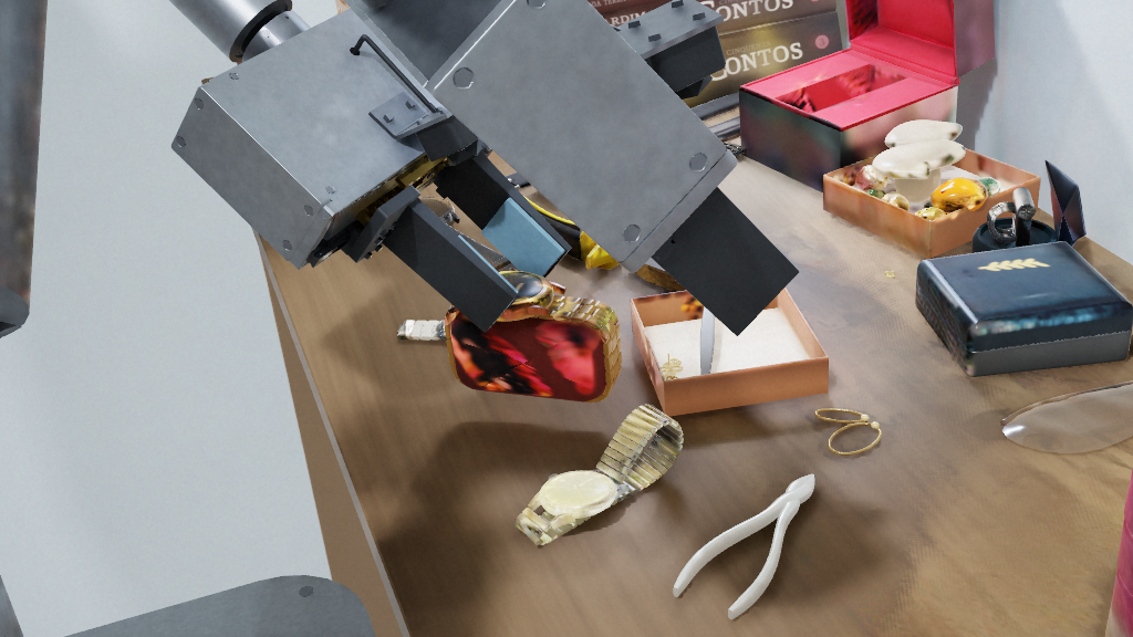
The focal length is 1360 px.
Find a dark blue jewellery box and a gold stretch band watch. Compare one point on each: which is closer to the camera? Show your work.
Dark blue jewellery box: at (979, 311), depth ≈ 69.2 cm
Gold stretch band watch: at (562, 498), depth ≈ 61.2 cm
Depths: 61.2 < 69.2
Closer: gold stretch band watch
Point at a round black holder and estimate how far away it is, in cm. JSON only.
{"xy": [994, 235], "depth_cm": 77.6}
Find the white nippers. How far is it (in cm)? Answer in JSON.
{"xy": [716, 545], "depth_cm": 59.0}
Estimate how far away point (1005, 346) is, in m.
0.687
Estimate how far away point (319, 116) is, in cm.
62.4
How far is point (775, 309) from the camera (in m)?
0.768
